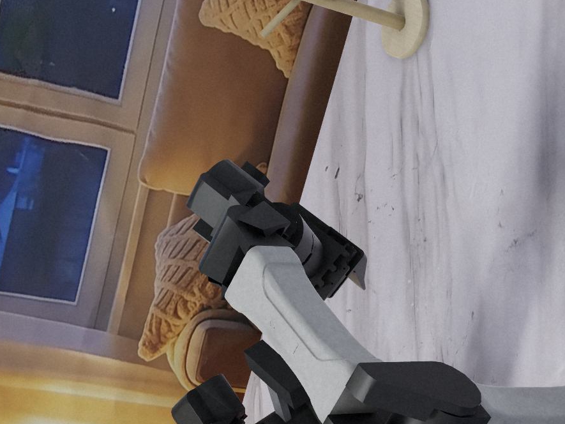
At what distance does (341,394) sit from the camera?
1.550m

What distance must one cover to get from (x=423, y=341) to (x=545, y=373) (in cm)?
23.5

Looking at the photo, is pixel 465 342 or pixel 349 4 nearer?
pixel 465 342

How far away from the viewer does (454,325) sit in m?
2.172

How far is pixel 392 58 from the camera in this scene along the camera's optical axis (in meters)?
2.378

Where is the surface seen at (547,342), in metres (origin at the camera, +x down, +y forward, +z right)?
(0.149, 2.025, 0.301)

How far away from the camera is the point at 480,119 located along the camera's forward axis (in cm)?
219.6

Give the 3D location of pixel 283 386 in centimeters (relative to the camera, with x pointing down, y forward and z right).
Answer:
(18.2, 185.6, 0.1)

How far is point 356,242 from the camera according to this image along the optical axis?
2.376 metres

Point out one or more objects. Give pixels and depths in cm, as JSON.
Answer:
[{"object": "wooden mug tree stand", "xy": [414, 11], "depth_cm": 233.1}]

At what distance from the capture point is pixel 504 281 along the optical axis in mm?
2106

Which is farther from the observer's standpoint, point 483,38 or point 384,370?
point 483,38

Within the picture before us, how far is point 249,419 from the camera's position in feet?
8.292

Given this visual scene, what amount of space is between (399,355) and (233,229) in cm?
63.4

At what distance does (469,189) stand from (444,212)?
0.175 ft

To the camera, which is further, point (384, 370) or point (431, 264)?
point (431, 264)

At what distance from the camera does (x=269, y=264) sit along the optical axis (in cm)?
164.1

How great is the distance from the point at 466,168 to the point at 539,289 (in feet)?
0.719
